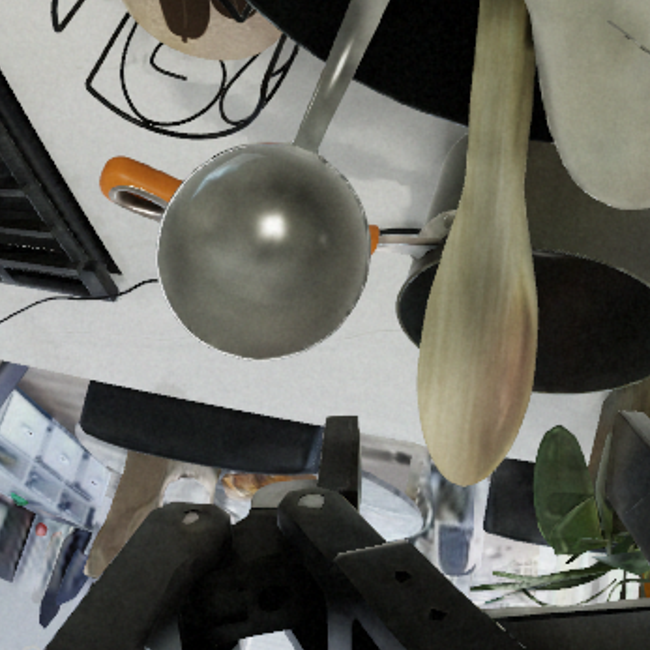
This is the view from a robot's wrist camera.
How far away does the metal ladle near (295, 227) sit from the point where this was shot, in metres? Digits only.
0.268
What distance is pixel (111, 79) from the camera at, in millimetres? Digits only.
483
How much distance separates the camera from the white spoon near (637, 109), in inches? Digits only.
8.3
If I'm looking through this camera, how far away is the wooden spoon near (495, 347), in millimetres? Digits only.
232
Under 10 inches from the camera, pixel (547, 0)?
yes
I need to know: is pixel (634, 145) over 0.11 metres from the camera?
yes
